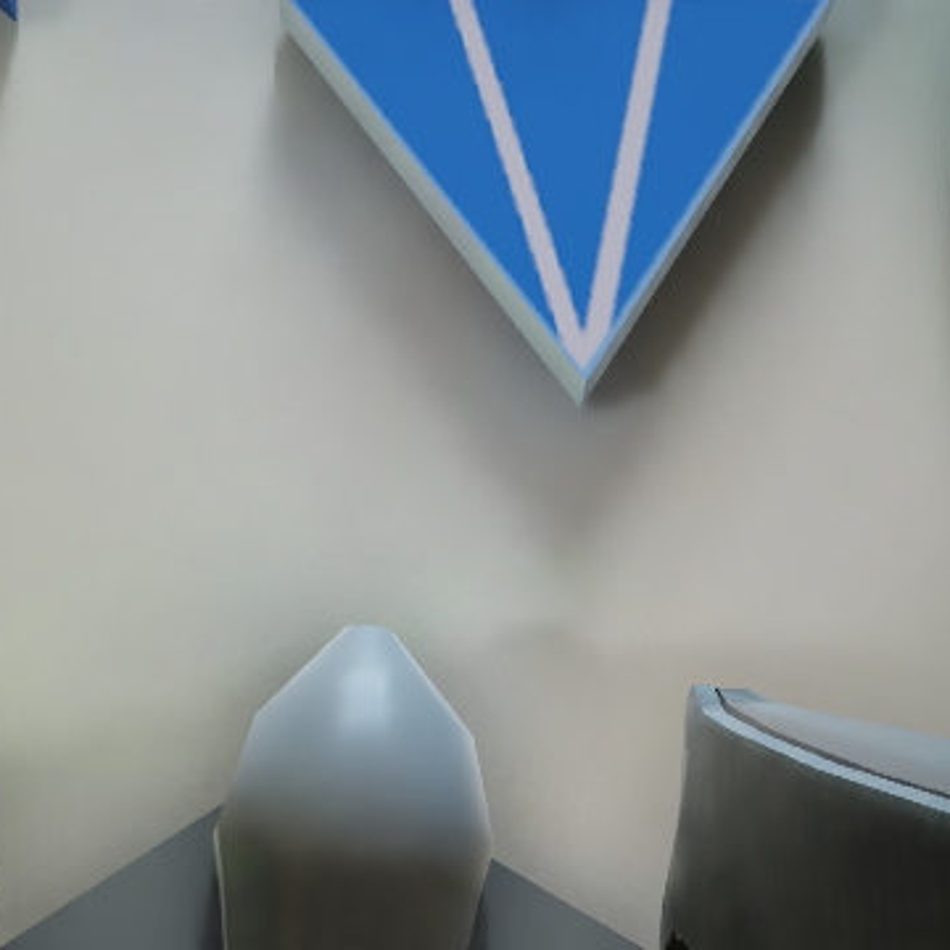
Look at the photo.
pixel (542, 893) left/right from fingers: Right 1 cm
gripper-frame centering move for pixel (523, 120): Right 1 cm, then up 3 cm
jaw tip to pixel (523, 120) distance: 6 cm
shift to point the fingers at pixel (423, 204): Right 0 cm, then up 2 cm
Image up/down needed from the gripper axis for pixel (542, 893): Down
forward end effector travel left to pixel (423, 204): 5 cm
